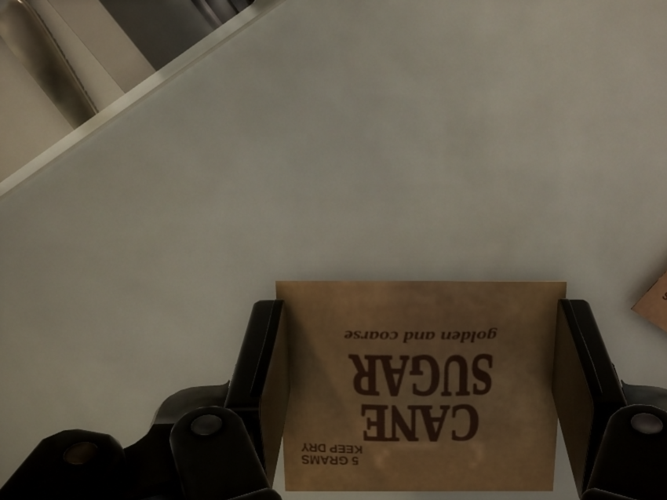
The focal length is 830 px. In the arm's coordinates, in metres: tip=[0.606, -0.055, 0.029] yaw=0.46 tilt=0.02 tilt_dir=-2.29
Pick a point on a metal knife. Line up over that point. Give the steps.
Metal knife: pixel (13, 20)
Spot straight below the gripper: (420, 253)
Gap right in the picture ≈ -0.164 m
Gap up in the picture ≈ 0.023 m
Picture right, in the arm's axes = (cos(yaw), sin(yaw)) = (cos(0.46), sin(0.46)) = (0.896, 0.444)
Picture up, in the arm's axes = (-sin(yaw), cos(yaw)) = (-0.444, 0.896)
Move = gap right · picture right + gap up · picture up = -0.164 · (0.896, 0.444) + 0.023 · (-0.444, 0.896) = (-0.157, -0.052) m
New position = tip + move = (0.606, -0.055) + (-0.157, -0.052) = (0.449, -0.107) m
Distance to move = √((-0.157)² + (-0.052)²) = 0.165 m
Lined up already (within 0.02 m)? 0.165 ≥ 0.02, so no
